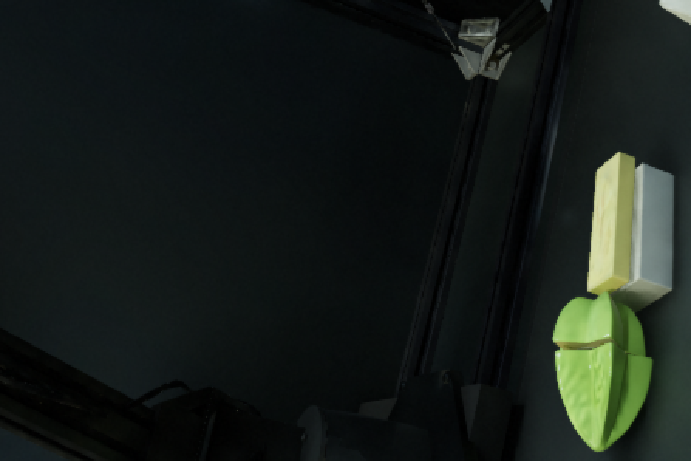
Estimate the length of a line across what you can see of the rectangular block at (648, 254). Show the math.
Physical size ≈ 7.7 cm
Edges: (637, 310), (666, 171)
Size in the image = √((666 - 637)² + (310 - 171)²) = 142 px
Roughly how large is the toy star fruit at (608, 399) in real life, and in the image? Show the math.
Physical size ≈ 4.5 cm
Edges: (601, 346), (615, 440)
Size in the image = √((615 - 601)² + (440 - 346)²) = 95 px
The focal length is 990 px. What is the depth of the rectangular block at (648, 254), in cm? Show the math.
Distance from the camera = focal length · physical size / size in the image = 990 · 7.7 / 142 = 53.7 cm
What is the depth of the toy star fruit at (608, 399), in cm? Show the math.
Distance from the camera = focal length · physical size / size in the image = 990 · 4.5 / 95 = 46.9 cm
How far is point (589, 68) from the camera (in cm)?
71.3
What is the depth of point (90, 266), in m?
0.79
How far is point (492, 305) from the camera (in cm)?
68.0
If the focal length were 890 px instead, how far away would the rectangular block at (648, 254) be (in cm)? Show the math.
Distance from the camera = focal length · physical size / size in the image = 890 · 7.7 / 142 = 48.3 cm
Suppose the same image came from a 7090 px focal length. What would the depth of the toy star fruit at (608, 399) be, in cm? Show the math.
Distance from the camera = focal length · physical size / size in the image = 7090 · 4.5 / 95 = 335.8 cm
